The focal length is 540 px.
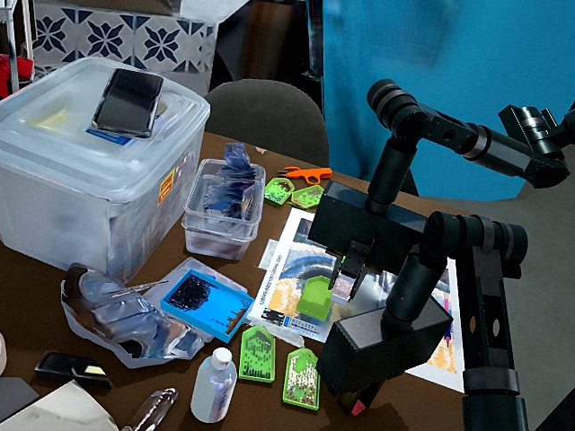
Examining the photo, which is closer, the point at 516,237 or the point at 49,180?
the point at 516,237

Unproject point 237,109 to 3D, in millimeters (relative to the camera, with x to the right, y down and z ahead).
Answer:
(-133, -284, 1447)

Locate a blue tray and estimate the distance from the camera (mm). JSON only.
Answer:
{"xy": [199, 305], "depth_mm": 766}

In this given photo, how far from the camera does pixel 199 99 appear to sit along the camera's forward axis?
2.911 feet

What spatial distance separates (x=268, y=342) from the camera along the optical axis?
771 millimetres

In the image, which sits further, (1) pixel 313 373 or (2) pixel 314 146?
(2) pixel 314 146

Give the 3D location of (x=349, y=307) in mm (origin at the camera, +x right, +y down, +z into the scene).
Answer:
(98, 147, 871)

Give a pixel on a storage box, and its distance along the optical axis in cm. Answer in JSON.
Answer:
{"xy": [68, 97], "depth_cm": 80.2}

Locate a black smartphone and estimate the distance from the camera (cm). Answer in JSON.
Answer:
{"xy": [127, 103], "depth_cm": 80.9}

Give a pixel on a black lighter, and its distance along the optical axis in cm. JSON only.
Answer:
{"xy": [58, 365], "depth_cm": 64.7}

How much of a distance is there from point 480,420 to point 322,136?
3.800ft

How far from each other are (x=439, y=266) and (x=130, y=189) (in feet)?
1.245

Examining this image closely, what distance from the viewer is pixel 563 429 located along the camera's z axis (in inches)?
29.06

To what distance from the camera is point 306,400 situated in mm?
712

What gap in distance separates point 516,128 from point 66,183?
69.6 centimetres

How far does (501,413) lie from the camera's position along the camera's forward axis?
0.461 metres

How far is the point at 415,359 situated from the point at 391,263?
0.480ft

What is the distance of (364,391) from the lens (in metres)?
0.721

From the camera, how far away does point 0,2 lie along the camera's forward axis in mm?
1014

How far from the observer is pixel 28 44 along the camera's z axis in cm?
126.3

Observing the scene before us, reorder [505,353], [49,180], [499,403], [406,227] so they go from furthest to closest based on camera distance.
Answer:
[406,227] > [49,180] > [505,353] > [499,403]
